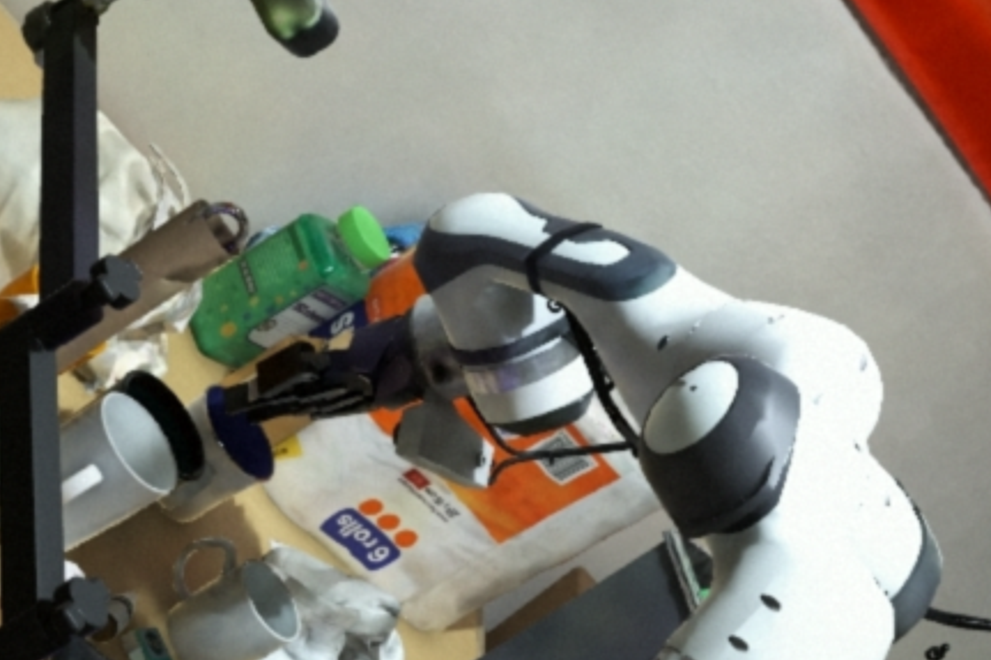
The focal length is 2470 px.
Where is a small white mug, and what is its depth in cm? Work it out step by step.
Location: (247, 619)
Edge pixels: (168, 633), (275, 574)
Size in the image = sqrt((275 - 168)^2 + (633 - 574)^2) = 122 px
Physical size: about 10.3 cm
Depth = focal length * physical size / size in the image = 2470 * 10.3 / 122 = 208.5 cm
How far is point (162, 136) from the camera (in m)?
2.50
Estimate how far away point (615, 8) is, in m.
2.42
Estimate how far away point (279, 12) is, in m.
1.23
